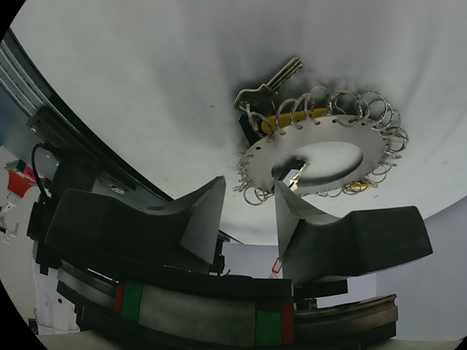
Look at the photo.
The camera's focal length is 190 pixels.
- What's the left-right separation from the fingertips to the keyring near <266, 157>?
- right: 1.4 cm
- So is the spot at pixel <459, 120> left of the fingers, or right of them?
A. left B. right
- B
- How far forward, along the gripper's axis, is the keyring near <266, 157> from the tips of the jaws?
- 1.4 cm
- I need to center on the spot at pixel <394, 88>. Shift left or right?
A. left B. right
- B
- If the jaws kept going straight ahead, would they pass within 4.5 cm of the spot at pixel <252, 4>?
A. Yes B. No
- B
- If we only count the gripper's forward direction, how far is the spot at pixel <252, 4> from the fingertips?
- 1.5 cm
